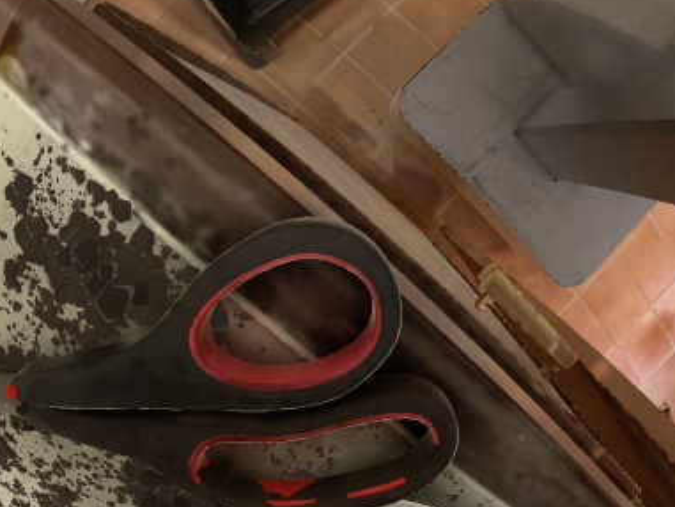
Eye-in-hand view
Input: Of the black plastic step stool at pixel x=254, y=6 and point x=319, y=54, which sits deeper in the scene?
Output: The farther one is point x=319, y=54.
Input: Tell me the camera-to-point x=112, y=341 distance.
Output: Around 10.4 cm.
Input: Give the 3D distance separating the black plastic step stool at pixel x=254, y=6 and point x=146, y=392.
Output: Around 80.8 cm, point to point.
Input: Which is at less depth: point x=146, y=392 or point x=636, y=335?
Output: That's point x=146, y=392.
